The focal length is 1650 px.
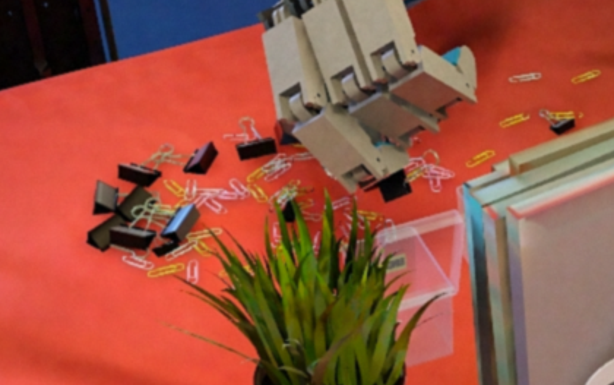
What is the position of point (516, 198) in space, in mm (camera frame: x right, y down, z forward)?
(109, 3, 855)

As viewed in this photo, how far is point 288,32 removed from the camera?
39.95 inches

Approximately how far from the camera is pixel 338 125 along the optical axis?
100.4 cm

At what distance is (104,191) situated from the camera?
1.283 metres

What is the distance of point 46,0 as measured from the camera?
1.828 metres

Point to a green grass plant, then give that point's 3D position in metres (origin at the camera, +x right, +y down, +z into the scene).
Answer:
(309, 366), at (0.001, 0.097, 0.915)

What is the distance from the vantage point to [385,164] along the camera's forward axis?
102.5 cm

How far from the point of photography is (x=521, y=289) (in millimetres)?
847

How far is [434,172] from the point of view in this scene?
1263 millimetres

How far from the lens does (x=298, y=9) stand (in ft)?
3.362

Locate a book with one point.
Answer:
[572,139]

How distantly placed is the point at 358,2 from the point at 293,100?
72 millimetres

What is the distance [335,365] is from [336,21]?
0.680 ft

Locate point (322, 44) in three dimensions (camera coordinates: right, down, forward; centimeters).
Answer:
(0.9, -8.9, 100.4)
